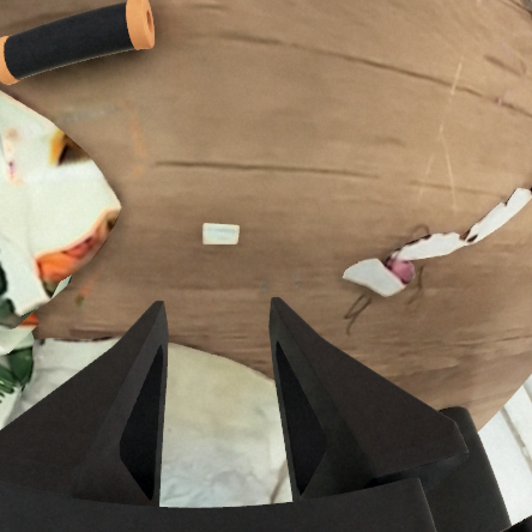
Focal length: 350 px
Query: does the black thread spool fall within 4 centimetres of gripper tips
Result: No.
Query: Tell me if the tool tip is pointed at point <230, 176> with no more than 1.9 centimetres of miss.
Result: No.
Query: Right or left: which way to slide the gripper toward the long white fabric scrap at <400, 271>?
Result: Right.
Query: Gripper aimed at point <182, 303>, within 3 centimetres?
Result: No.
Query: hmm, point <118, 174>... left of my hand or right?
Result: Left.
